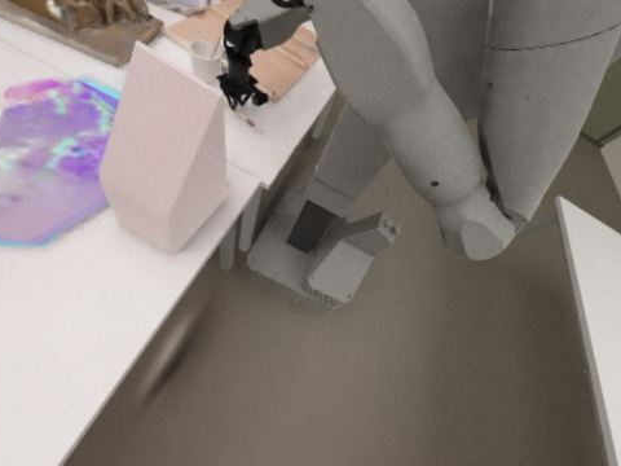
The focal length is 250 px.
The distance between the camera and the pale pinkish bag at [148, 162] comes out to 0.485 m.
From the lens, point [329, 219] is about 0.953 m away.
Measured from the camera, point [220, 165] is 0.584 m away.
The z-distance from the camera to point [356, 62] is 0.265 m.
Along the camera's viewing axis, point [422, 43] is 0.271 m out.
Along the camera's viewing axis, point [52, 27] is 0.787 m out.
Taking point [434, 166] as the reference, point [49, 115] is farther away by 0.351 m.
